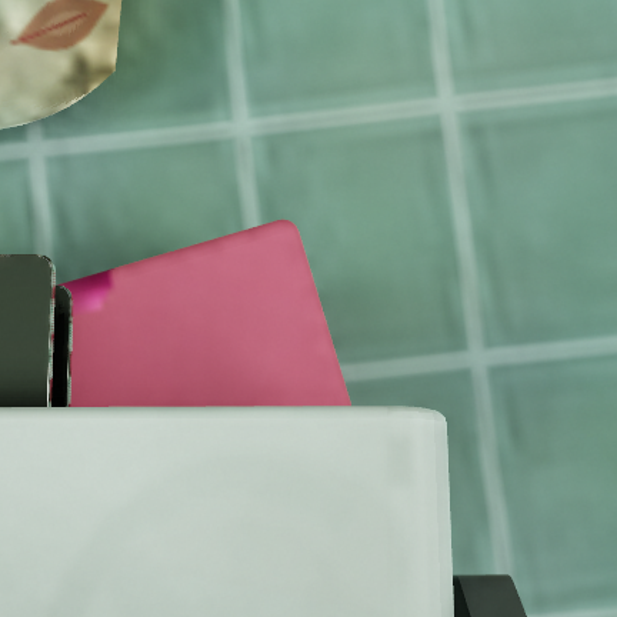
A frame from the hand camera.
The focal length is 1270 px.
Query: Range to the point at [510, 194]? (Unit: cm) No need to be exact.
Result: Approx. 24 cm
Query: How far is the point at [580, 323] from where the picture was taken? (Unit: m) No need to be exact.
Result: Approx. 0.24 m
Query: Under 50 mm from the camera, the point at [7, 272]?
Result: No
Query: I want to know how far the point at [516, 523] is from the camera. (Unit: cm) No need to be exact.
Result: Approx. 23 cm
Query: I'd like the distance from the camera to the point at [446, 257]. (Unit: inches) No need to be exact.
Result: Approx. 9 in
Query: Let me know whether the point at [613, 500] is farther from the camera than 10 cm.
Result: Yes
